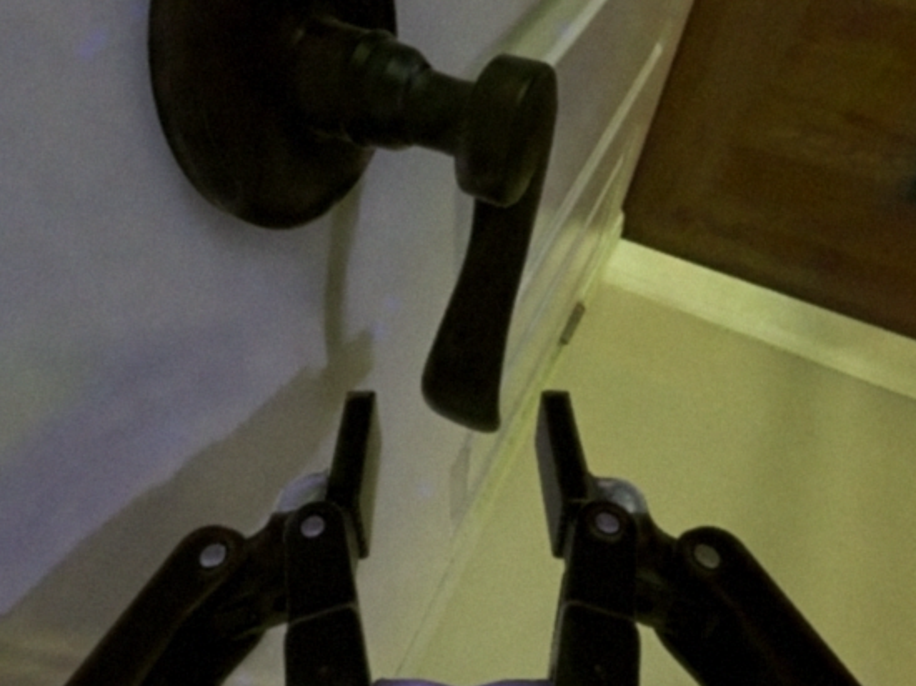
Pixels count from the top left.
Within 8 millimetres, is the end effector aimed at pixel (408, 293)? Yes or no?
No.

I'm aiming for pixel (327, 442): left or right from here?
Left.

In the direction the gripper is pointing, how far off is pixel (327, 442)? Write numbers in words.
Twenty-three millimetres.

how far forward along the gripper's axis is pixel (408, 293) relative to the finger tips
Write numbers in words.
Sixty-seven millimetres.

